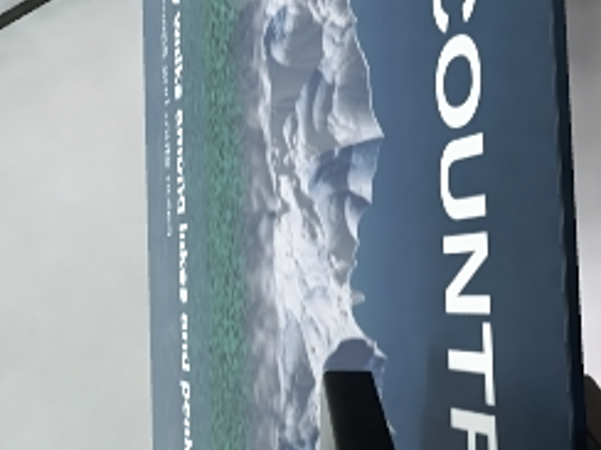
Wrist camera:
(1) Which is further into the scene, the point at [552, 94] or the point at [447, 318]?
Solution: the point at [447, 318]
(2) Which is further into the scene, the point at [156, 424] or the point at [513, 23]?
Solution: the point at [156, 424]
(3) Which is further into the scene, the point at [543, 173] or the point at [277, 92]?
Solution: the point at [277, 92]
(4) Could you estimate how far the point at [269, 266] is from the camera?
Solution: 25.0 cm
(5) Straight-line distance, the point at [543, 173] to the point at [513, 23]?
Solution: 2.2 cm
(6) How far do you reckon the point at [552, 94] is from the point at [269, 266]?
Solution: 11.6 cm
